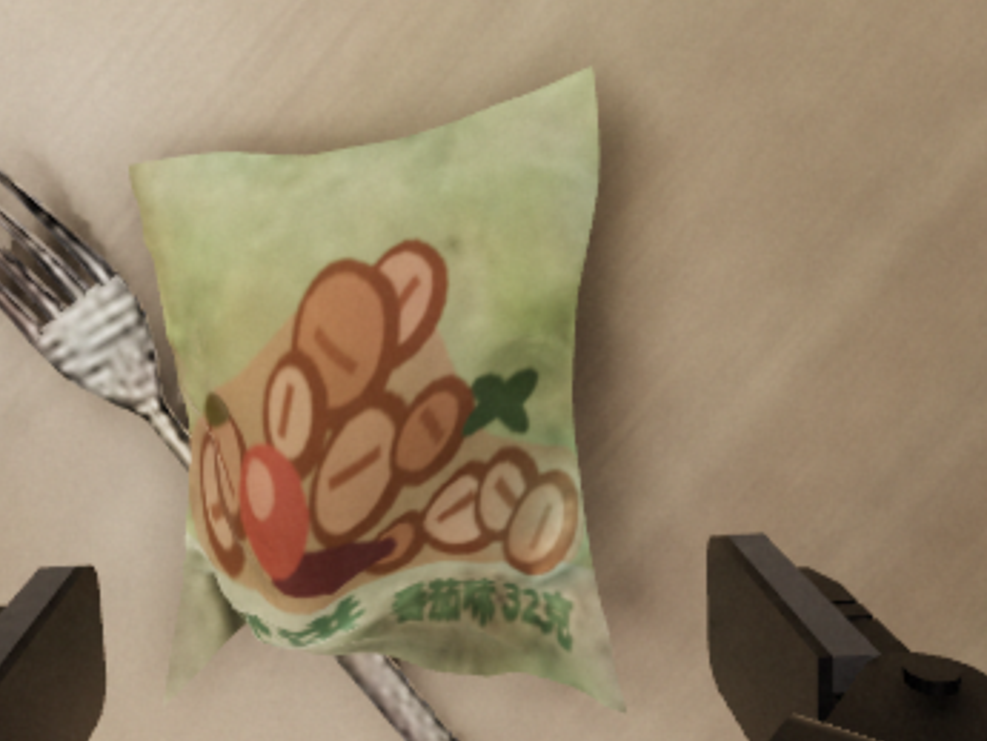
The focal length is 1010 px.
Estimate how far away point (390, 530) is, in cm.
18.1
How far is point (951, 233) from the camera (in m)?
0.214
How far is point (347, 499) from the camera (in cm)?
17.5
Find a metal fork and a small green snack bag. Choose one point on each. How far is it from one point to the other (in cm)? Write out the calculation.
Metal fork: at (104, 353), depth ≈ 21.2 cm
Small green snack bag: at (436, 424), depth ≈ 18.5 cm
Gap in the image plane ≈ 7.0 cm
Depth gap = 21.2 − 18.5 = 2.7 cm
Straight-line distance = √(gap in the image plane² + depth gap²) = √(7.0² + 2.7²) = 7.5 cm
